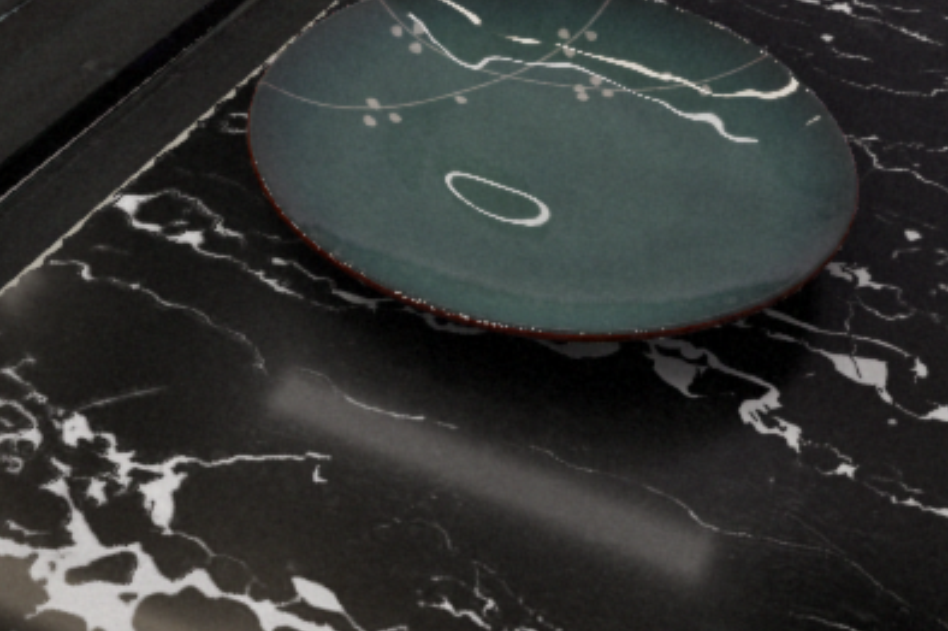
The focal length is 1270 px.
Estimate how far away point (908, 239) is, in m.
0.47
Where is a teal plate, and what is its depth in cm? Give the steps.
Pixel: (569, 225)
Edge pixels: (250, 158), (854, 158)
Span in pixels = 854 - 250 = 604 px
Actual span ≈ 21.1 cm
Depth = focal length · actual span / span in pixels = 1270 · 21.1 / 604 = 44.4 cm
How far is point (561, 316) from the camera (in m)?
0.39
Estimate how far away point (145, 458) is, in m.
0.36
